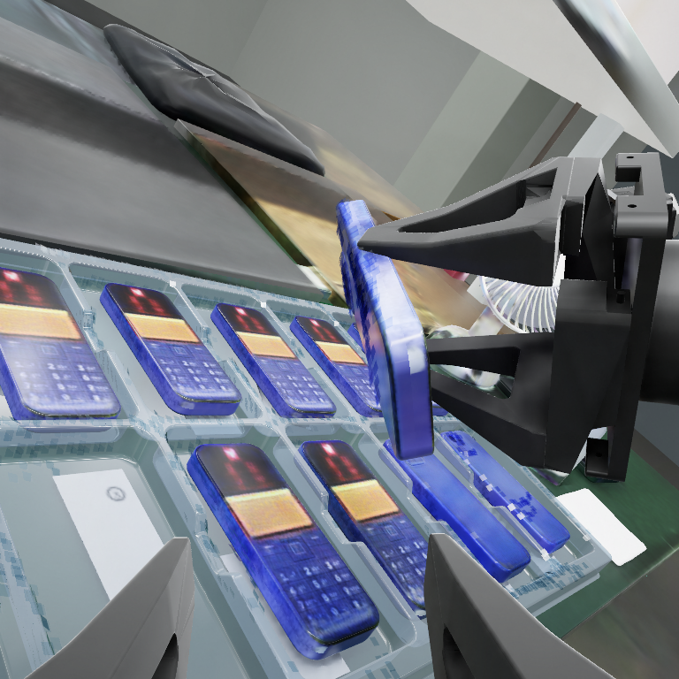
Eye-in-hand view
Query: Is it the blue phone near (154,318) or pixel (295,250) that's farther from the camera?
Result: pixel (295,250)
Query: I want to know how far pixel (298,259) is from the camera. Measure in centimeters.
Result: 74.4 cm
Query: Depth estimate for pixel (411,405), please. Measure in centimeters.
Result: 19.3 cm
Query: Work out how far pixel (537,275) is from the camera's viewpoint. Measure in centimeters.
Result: 19.1 cm
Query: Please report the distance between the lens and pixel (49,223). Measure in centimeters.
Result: 46.0 cm
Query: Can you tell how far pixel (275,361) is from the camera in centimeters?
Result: 47.5 cm
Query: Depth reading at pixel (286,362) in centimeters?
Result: 48.5 cm
